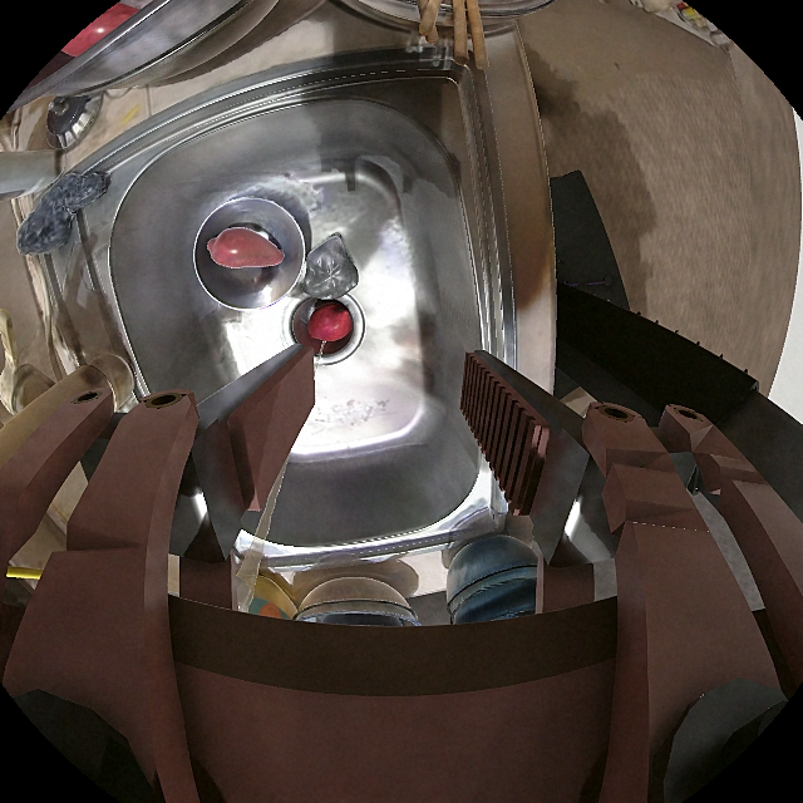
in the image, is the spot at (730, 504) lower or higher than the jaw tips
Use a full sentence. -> In the image, the spot at (730, 504) appears lower than the jaw tips.
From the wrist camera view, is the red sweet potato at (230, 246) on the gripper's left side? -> Yep
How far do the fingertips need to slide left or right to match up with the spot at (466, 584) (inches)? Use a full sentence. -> With respect to the gripper tips, the lateral displacement of the spot at (466, 584) is 3.3 in right.
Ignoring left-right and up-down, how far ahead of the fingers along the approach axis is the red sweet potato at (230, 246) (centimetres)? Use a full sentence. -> Along the tool axis, the red sweet potato at (230, 246) sits beyond the tool tip by 24.3 cm.
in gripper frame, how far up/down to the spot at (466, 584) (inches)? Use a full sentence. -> In the gripper's own frame, the vertical correction needed to align with the spot at (466, 584) is 11.5 in down.
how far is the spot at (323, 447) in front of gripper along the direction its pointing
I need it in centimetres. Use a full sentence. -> Only counting the approach direction, the spot at (323, 447) is forward of the fingertip plane by 34.7 cm.
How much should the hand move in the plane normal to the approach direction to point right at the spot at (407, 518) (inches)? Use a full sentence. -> The in-plane displacement from the gripper axis to the spot at (407, 518) amounts to 0.8 in right and 10.1 in down.
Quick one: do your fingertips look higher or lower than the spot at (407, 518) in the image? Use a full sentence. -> In the image, the fingertips appear higher than the spot at (407, 518).
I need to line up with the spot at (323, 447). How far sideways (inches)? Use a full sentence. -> The off-center distance of the spot at (323, 447) from the gripper centerline is 4.1 in left.
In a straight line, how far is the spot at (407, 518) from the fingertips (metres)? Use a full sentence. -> The spot at (407, 518) sits 0.343 m from the gripper's fingertips.
